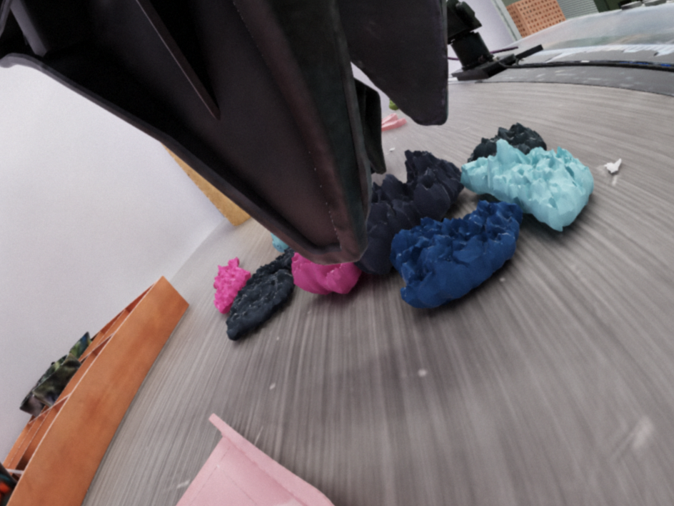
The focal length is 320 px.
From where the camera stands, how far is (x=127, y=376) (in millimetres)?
230

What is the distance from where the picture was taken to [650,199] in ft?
0.269

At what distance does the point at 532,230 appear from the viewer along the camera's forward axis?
0.118 m

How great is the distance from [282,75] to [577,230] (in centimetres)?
12.0

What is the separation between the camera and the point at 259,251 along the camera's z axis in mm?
349

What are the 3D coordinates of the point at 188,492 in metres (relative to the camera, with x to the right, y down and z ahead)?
(-0.064, 0.102, 0.103)

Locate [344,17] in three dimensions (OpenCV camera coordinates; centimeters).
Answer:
(0.2, -8.8, 9.9)

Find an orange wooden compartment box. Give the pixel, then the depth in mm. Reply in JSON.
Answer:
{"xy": [88, 400], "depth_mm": 184}

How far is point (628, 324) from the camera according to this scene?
0.061 m

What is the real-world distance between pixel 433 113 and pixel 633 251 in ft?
0.286

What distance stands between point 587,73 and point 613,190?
0.752ft

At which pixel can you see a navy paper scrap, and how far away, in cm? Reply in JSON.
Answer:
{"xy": [457, 262], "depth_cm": 10.7}

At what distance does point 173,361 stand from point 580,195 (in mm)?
291

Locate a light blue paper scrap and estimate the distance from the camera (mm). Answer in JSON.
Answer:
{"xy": [505, 177], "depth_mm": 122}

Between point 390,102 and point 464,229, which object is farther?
point 390,102

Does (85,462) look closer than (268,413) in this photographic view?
No

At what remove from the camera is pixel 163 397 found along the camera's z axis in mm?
194

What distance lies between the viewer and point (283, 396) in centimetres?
12.8

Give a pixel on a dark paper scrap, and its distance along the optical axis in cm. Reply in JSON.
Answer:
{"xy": [257, 294], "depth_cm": 21.5}

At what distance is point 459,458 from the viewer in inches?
2.61
